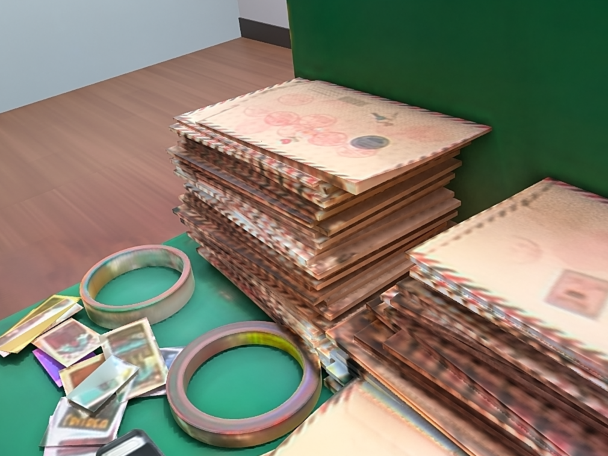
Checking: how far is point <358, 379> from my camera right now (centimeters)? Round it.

38

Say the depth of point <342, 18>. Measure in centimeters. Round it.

50

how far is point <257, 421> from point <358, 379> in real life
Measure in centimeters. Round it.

6

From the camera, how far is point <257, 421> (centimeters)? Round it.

37

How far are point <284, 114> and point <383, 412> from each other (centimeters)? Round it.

23

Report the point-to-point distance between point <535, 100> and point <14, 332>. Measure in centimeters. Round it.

39

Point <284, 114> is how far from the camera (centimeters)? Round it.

48

